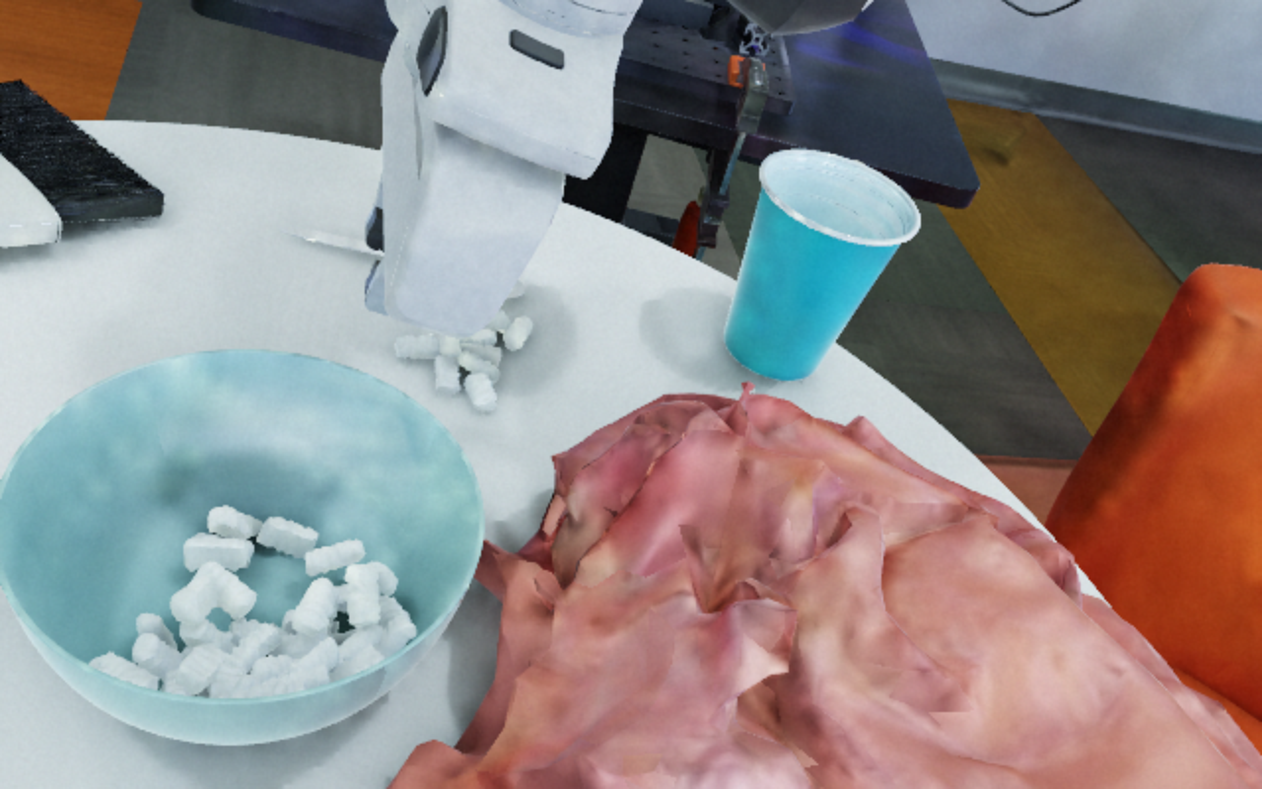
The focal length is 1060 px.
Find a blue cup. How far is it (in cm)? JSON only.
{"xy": [801, 208], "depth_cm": 64.3}
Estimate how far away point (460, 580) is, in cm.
41.7
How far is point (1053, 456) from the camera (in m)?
1.945
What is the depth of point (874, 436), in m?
0.486
